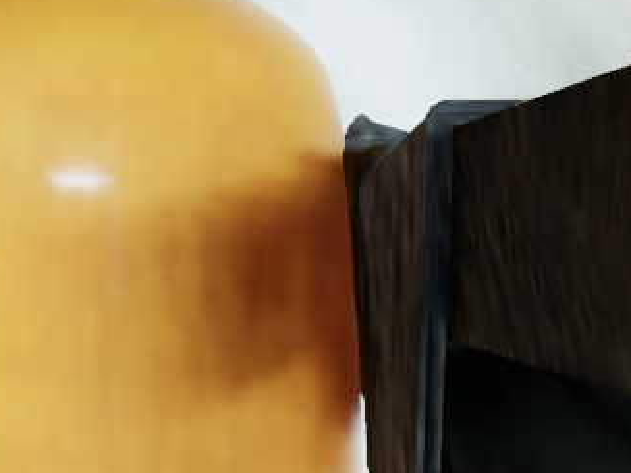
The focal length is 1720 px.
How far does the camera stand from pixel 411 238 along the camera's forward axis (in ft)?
0.259

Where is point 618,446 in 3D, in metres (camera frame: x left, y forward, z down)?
(-0.014, 0.081, 0.010)

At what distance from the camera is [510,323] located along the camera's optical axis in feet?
0.221

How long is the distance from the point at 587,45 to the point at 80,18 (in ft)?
0.165

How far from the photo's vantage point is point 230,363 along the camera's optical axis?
8.4cm

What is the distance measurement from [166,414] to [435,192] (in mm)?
17

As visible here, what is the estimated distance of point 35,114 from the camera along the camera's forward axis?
7.9 cm

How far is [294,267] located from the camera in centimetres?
8.7

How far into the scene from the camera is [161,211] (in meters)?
0.081

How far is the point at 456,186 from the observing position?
0.075 metres

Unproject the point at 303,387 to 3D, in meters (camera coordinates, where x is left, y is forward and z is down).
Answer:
(0.001, 0.088, 0.008)

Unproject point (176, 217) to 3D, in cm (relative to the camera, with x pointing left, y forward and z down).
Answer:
(0.7, 8.1, -0.1)

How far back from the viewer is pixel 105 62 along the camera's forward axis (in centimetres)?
8.1

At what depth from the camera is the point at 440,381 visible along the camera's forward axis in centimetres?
7.9
